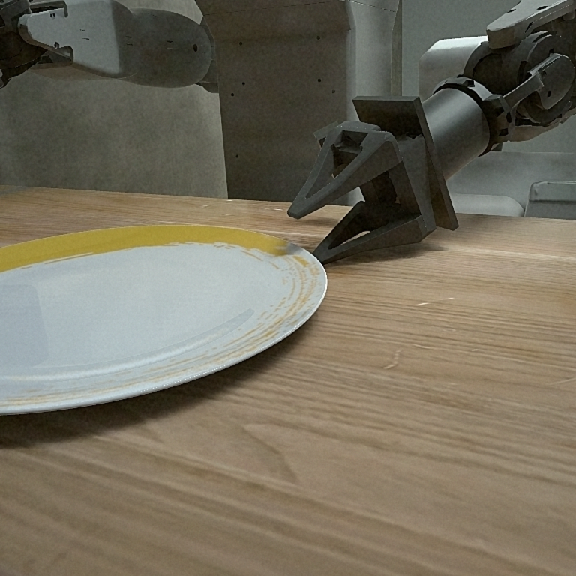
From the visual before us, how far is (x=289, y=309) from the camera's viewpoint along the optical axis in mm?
294

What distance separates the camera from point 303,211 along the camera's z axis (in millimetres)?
364

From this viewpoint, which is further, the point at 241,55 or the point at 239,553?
the point at 241,55

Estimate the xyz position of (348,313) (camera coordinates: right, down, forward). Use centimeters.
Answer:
(3.4, 1.4, 31.2)

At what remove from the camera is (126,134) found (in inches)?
48.18

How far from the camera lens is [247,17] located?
2.108 ft

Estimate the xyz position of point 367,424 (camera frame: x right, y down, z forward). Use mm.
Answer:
(30, 52, 213)

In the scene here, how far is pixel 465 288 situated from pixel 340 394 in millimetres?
143

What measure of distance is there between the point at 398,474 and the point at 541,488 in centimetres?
4.4

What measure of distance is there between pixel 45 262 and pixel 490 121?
33.7 cm

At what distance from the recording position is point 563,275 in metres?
0.351

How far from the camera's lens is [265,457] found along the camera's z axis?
198mm

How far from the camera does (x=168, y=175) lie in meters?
1.362

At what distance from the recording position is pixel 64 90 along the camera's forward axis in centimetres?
106.7

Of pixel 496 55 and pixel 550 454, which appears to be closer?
pixel 550 454

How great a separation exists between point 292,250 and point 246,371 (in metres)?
0.140

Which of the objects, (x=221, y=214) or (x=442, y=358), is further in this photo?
(x=221, y=214)
